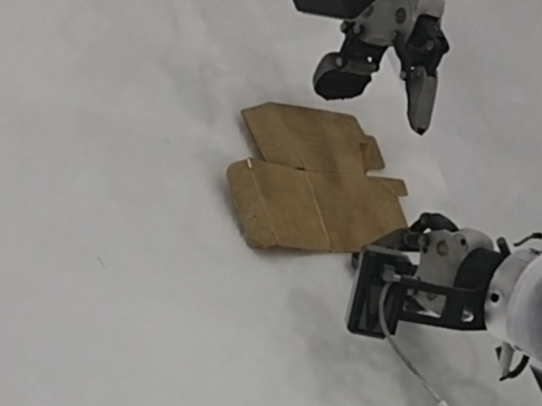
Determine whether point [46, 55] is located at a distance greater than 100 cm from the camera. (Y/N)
N
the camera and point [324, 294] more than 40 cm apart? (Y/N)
Y
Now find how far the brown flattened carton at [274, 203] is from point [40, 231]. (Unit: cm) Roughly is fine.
approx. 21 cm
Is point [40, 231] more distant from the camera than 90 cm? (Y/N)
N
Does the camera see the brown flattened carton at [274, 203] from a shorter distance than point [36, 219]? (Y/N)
N
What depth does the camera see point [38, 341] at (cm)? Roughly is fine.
approx. 63 cm
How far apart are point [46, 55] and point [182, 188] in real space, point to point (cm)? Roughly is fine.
approx. 15 cm
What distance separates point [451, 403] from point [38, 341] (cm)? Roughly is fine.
approx. 37 cm
